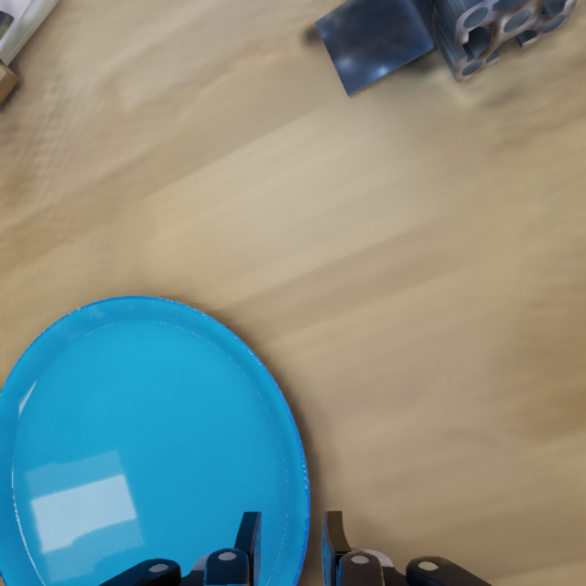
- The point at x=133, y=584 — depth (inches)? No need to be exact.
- ~5 in
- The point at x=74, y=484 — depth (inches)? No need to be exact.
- ~9 in
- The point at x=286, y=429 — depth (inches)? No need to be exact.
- ~8 in
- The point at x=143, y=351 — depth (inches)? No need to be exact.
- ~9 in
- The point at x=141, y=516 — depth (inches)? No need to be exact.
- ~9 in
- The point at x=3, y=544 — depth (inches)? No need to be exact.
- ~10 in
